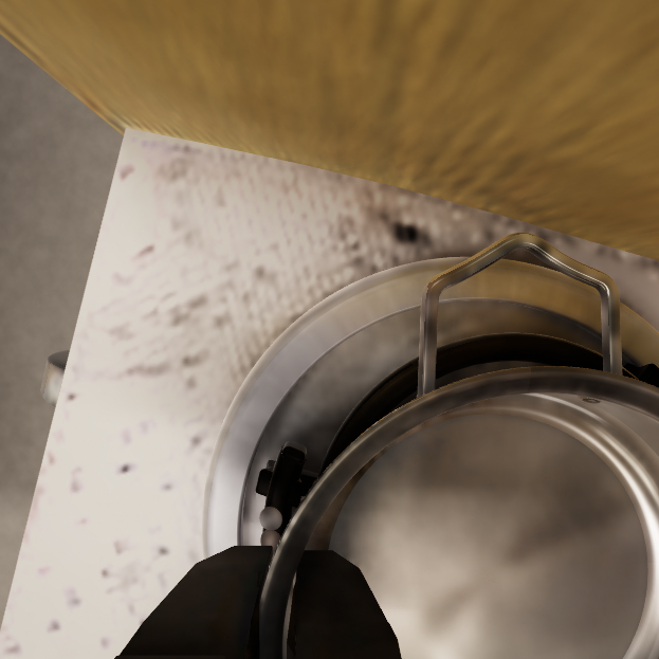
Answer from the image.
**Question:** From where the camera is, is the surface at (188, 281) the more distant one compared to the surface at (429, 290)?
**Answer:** Yes.

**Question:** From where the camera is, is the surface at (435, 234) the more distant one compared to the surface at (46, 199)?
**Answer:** No.

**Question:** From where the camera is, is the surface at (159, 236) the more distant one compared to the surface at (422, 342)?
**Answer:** Yes.

